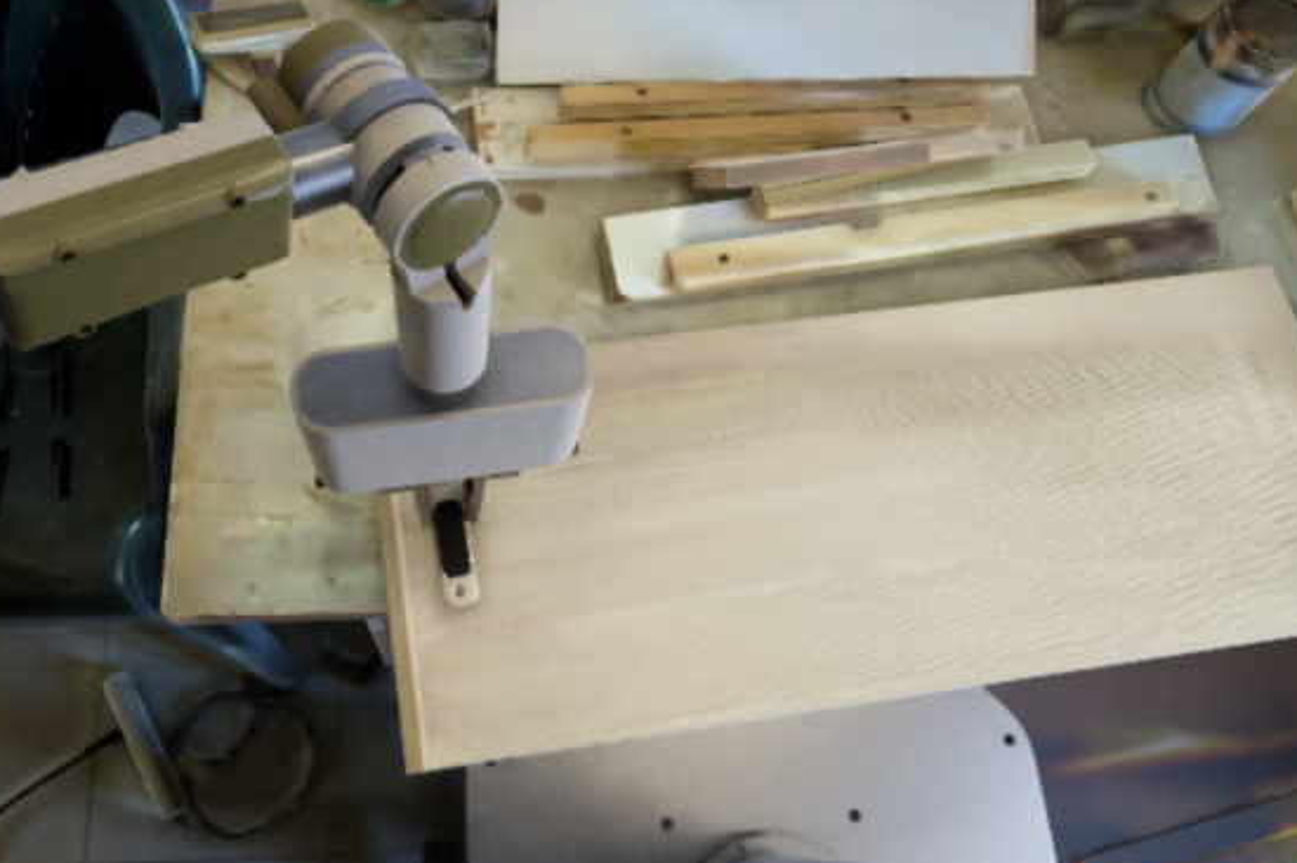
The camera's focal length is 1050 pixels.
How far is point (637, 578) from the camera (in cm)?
69.7
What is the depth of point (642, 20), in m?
0.840
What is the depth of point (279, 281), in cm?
78.6
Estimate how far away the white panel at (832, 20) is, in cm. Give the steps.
True size ≈ 42.2 cm
Edges: (497, 27), (1034, 17)
Size in the image = √((1034 − 497)² + (27 − 17)²) = 537 px
Distance from the camera = focal length × true size / size in the image = 1050 × 42.2 / 537 = 82.5 cm
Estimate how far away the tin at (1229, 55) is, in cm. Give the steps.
True size ≈ 7.3 cm
Edges: (1202, 28), (1268, 94)
Size in the image = √((1268 − 1202)² + (94 − 28)²) = 93 px
Distance from the camera = focal length × true size / size in the image = 1050 × 7.3 / 93 = 82.4 cm
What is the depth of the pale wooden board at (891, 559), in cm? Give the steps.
True size ≈ 27.3 cm
Edges: (853, 313), (913, 695)
Size in the image = √((913 − 853)² + (695 − 313)²) = 387 px
Distance from the camera = focal length × true size / size in the image = 1050 × 27.3 / 387 = 74.1 cm
